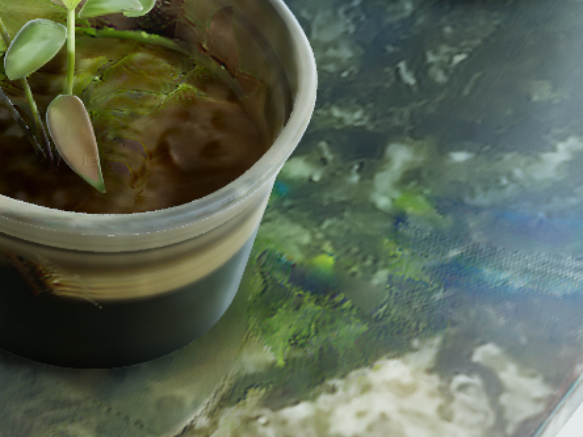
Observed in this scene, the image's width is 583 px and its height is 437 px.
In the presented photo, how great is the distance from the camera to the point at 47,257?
854 millimetres

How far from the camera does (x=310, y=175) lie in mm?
953

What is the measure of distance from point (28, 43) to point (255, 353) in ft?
0.34

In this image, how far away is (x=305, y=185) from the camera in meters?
0.95

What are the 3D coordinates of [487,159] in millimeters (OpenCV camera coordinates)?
(55, -17, 961)

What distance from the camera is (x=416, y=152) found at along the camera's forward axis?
96.1cm

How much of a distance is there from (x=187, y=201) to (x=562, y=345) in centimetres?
10.8

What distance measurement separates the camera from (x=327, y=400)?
0.90 meters

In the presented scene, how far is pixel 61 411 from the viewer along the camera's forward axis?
0.89m

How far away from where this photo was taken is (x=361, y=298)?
921mm

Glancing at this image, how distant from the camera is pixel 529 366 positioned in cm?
90.8

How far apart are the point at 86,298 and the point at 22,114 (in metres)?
0.07

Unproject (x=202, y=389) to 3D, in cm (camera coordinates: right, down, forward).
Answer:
(-2.3, 4.5, 89.5)

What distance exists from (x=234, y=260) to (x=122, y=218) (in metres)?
0.06

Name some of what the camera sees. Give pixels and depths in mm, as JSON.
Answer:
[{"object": "small brown plant pot", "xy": [159, 141], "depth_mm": 906}]
